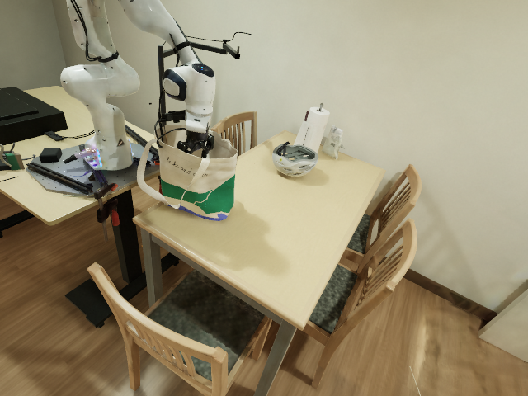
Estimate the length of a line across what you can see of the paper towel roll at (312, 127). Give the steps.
Physical span ≈ 13.9 cm
Opposite edges: (302, 124), (324, 132)
Span in pixels = sqrt((324 - 302)^2 + (132 - 124)^2) = 23 px
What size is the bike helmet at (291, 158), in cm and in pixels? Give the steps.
Physical span ≈ 23.6 cm
Opposite edges: (272, 152), (314, 166)
Span in pixels = sqrt((314 - 272)^2 + (166 - 152)^2) = 44 px
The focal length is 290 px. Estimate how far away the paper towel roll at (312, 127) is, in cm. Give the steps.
Distance from the camera = focal length * physical span / span in pixels = 290 * 13.9 / 23 = 175.3 cm
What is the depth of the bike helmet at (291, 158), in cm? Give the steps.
Distance from the camera = focal length * physical span / span in pixels = 290 * 23.6 / 44 = 155.5 cm
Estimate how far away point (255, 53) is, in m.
2.037
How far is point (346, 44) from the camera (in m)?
1.713
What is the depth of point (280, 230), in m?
1.219
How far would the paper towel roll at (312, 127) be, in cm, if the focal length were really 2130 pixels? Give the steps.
Distance from the camera = focal length * physical span / span in pixels = 2130 * 13.9 / 23 = 1287.3 cm
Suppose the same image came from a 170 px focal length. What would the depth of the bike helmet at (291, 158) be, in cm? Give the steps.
Distance from the camera = focal length * physical span / span in pixels = 170 * 23.6 / 44 = 91.2 cm
